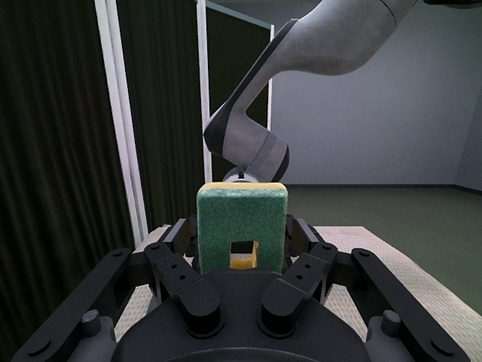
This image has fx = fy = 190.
Query: Verify: TCP axis passes within 40 mm of the spot at pixel (273, 148). Return JSON.
Result: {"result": false}
Query: How far past the fingertips, in the pointing direction, is the spot at pixel (273, 148) in mm? Return JSON.
Result: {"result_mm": 208}
Query: How far laterally do the gripper fingers have to travel to be aligned with the spot at pixel (242, 254) in mm? Return JSON. Count left as positive.
Result: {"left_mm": -3}
Query: State the lateral offset of the spot at pixel (250, 94) with respect to the gripper tips. Use mm. Return JSON. Positive means left.
Result: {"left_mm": -16}
Query: in the cam frame, jaws up or down toward the spot at pixel (250, 94)
Return JSON.
Result: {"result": "up"}
